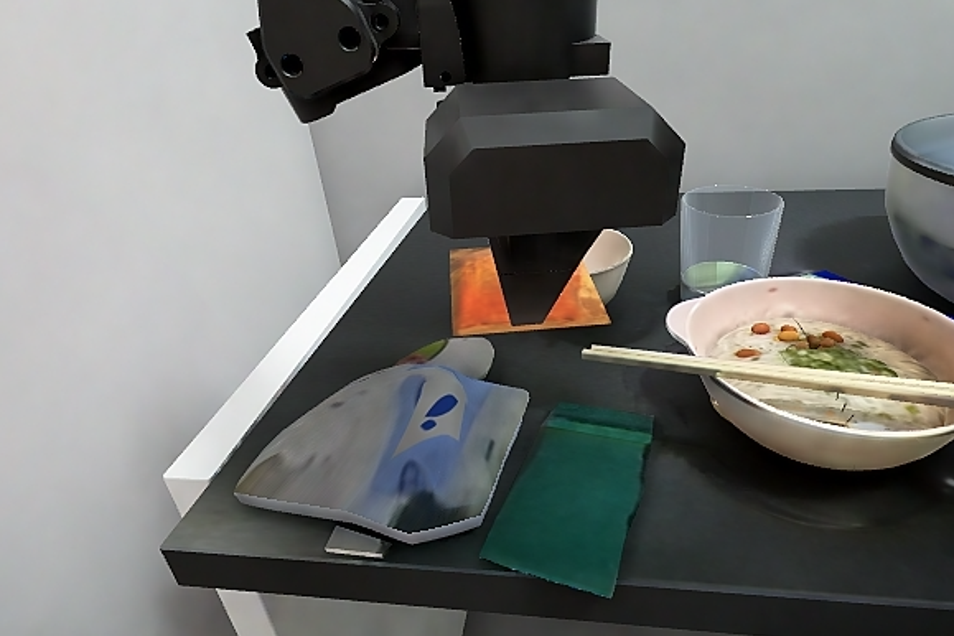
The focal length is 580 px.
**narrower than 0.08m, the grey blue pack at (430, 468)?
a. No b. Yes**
a.

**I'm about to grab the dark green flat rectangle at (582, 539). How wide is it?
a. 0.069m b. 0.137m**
a.

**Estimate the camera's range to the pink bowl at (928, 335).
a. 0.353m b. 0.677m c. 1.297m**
a.

